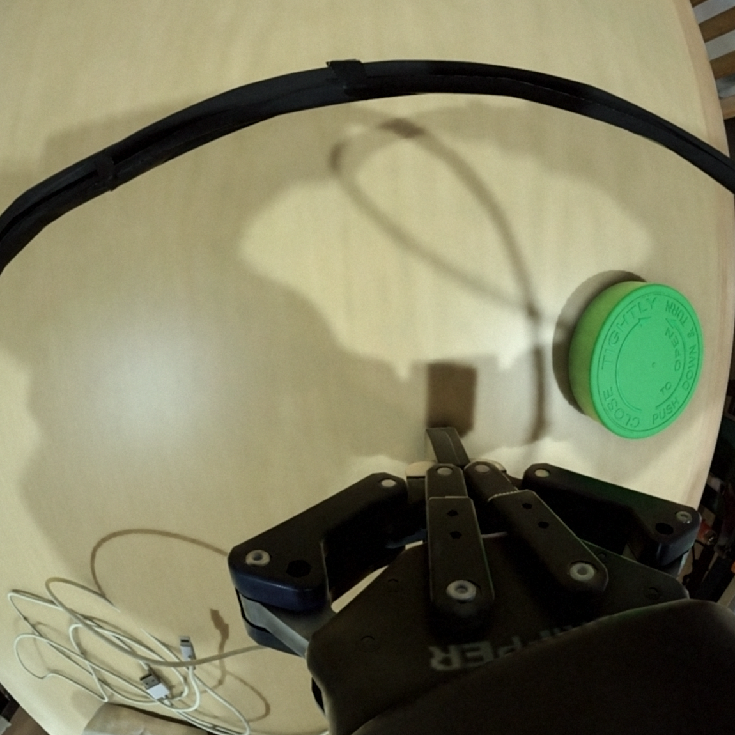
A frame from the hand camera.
<question>Do you think the spot at pixel (222, 606) or the green jar lid at (618, 389) is closer to the camera?</question>
<answer>The green jar lid at (618, 389), I think.</answer>
<question>Give the depth of the spot at pixel (254, 693) relative to the camera. [inches]</question>
<answer>The camera is 8.5 in from the spot at pixel (254, 693).</answer>
<question>What is the distance between the camera and the spot at pixel (527, 176) in inches?</question>
<answer>Estimated at 5.7 in.</answer>
<question>How far from the camera would you say the white charging cable at (154, 686) is in inches?</question>
<answer>Roughly 8.1 in.</answer>
<question>What is the depth value of the spot at pixel (156, 134) in inches?</question>
<answer>Somewhere near 2.5 in.</answer>
<question>Where along the depth axis is the spot at pixel (326, 193), counting from the camera in inches?</question>
<answer>Its depth is about 5.7 in.</answer>
<question>What is the Euclidean distance between the white charging cable at (154, 686) and the spot at pixel (326, 193) in inches?</question>
<answer>About 13.7 in, straight-line.</answer>
